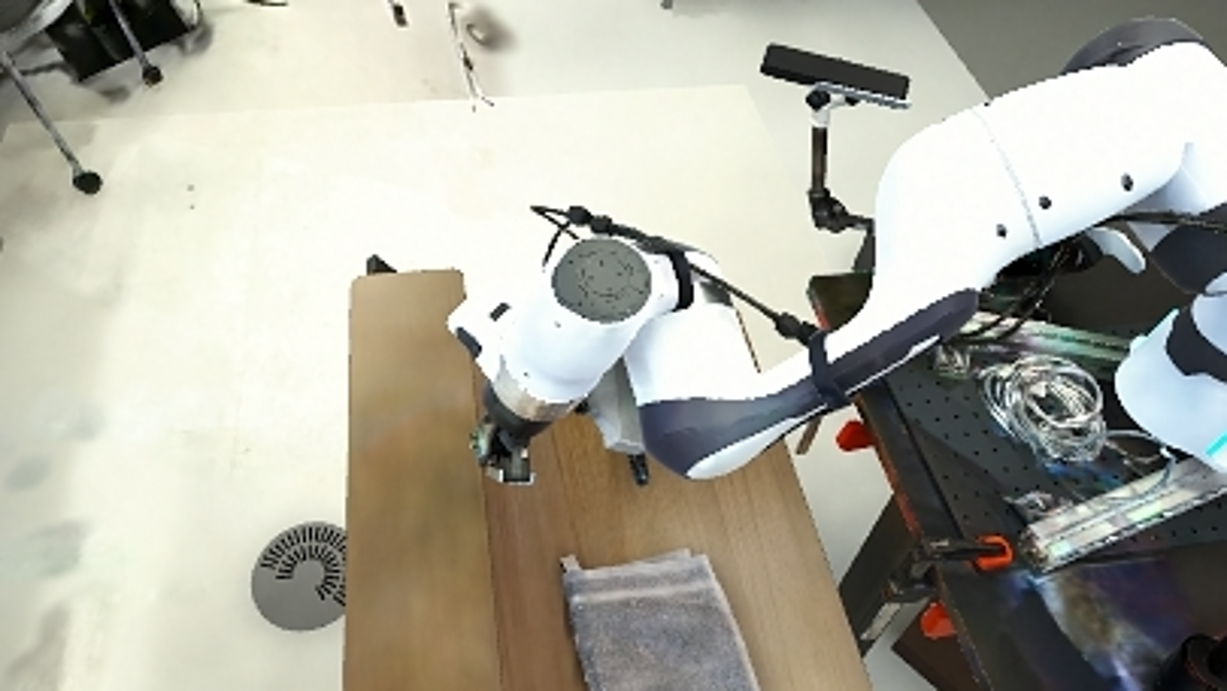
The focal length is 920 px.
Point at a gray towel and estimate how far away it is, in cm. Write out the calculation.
Location: (665, 613)
Opposite edges: (579, 651), (732, 613)
Span in the image = √((732 − 579)² + (651 − 613)²) = 158 px
True span ≈ 17.6 cm
Depth = focal length × true span / span in the image = 920 × 17.6 / 158 = 102.5 cm
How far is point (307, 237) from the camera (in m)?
2.398
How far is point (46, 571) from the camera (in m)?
1.776
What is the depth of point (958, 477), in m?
1.074
